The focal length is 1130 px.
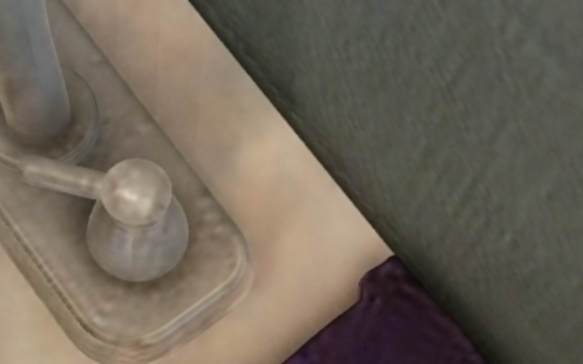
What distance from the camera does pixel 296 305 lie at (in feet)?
1.157

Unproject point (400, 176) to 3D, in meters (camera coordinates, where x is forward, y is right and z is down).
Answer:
(0.330, 0.032, -0.002)

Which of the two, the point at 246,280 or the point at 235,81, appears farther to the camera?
the point at 235,81

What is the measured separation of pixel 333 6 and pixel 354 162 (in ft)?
0.221

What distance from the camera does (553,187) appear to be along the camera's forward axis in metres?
0.260

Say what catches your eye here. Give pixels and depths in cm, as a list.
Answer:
- tap handle [129,235]: 30.8 cm
- spout [7,6]: 25.9 cm

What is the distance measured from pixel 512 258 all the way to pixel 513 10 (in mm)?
89

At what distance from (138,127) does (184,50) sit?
0.131ft

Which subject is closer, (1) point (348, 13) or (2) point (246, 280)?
(1) point (348, 13)

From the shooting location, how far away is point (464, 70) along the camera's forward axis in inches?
10.38

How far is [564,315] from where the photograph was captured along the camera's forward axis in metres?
0.293

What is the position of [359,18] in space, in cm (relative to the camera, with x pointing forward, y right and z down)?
(29.4, 1.8, -4.2)

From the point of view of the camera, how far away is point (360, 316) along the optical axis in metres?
0.345

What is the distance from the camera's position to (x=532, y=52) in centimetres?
23.5

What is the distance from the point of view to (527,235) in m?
0.285

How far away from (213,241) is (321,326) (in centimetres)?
4.4

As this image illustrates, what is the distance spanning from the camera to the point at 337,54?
0.318m

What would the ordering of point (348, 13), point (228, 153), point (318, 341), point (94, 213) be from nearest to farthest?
point (348, 13)
point (94, 213)
point (318, 341)
point (228, 153)
